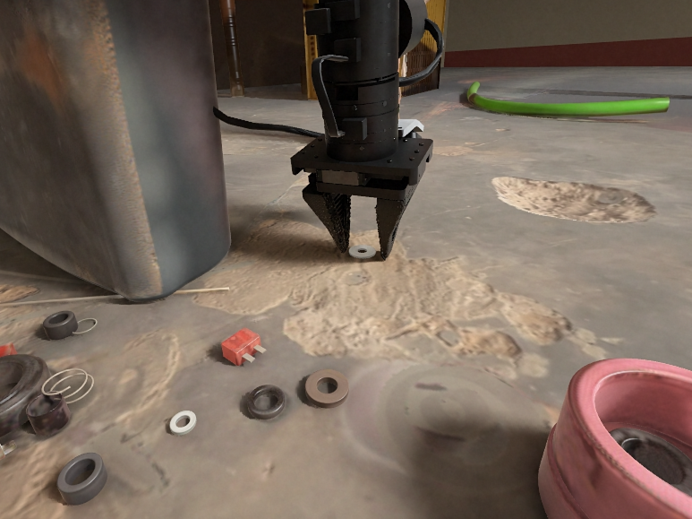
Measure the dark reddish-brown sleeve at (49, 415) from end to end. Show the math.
Real span ≈ 2.2 cm
Endpoints: (40, 395), (57, 431)
Span in pixels = √((57 − 40)² + (431 − 395)²) = 40 px
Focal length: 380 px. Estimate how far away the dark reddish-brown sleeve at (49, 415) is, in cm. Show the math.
Depth = focal length × real span ÷ span in pixels = 380 × 2.2 ÷ 40 = 20.9 cm
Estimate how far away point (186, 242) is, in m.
0.308
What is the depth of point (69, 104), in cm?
23.6
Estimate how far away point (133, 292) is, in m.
0.296
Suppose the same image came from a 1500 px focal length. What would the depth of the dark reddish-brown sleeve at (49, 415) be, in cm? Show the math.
Depth = focal length × real span ÷ span in pixels = 1500 × 2.2 ÷ 40 = 82.5 cm
